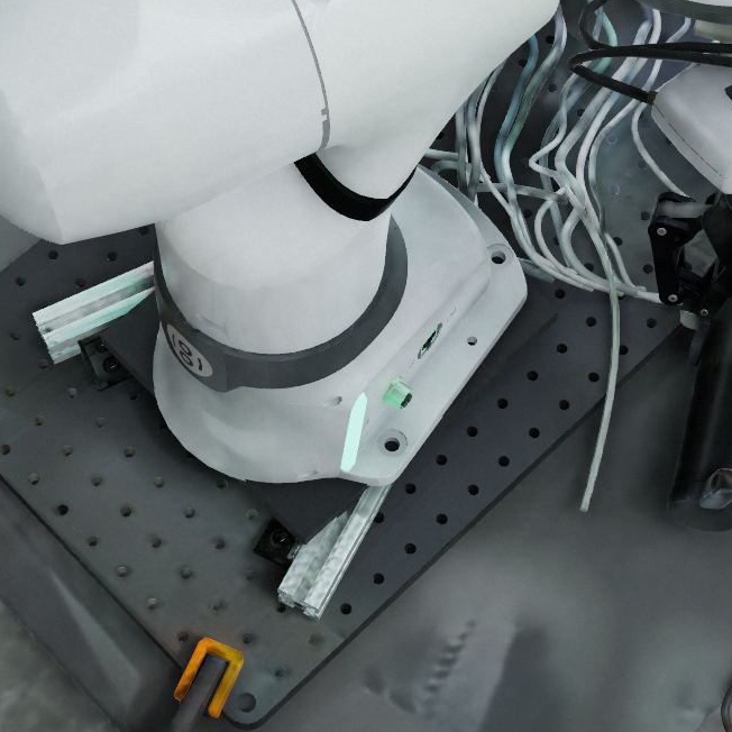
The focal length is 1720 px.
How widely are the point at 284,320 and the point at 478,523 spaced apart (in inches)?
9.85

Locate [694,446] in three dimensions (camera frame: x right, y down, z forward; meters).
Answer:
(0.181, 0.044, 0.957)

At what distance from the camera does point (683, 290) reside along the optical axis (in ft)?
3.15

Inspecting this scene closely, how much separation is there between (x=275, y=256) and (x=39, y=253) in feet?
1.08

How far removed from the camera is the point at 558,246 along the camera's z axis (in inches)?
41.31

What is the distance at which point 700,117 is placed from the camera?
823 mm

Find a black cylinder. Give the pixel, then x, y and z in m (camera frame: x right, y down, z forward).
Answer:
(702, 506), at (0.182, 0.076, 0.937)

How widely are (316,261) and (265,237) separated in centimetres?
2.4

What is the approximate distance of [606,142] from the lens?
3.540 feet

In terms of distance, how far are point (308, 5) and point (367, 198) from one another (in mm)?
122

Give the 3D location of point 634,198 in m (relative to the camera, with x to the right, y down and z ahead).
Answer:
(0.165, -0.103, 1.064)

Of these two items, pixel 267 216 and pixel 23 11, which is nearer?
pixel 23 11

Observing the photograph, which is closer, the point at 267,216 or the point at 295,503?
the point at 267,216

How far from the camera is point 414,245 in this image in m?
0.91

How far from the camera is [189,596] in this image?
95.6 centimetres

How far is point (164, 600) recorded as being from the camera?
95.5 cm

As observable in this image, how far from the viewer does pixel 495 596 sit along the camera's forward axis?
97.8 cm

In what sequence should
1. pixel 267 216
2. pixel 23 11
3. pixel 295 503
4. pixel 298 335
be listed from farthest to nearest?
1. pixel 295 503
2. pixel 298 335
3. pixel 267 216
4. pixel 23 11
